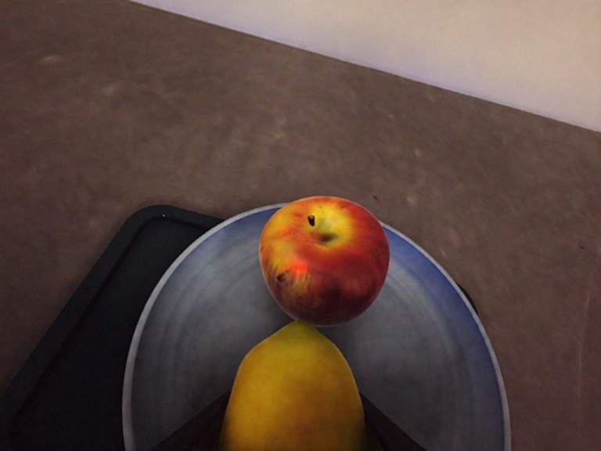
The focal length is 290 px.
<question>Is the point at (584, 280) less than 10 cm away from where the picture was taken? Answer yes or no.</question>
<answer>No</answer>
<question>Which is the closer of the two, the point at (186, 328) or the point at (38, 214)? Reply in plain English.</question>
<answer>Of the point at (186, 328) and the point at (38, 214), nearest the camera position is the point at (186, 328).</answer>
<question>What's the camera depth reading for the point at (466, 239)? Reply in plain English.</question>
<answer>Along the camera's viewing axis, the point at (466, 239) is 27.7 cm out.</answer>
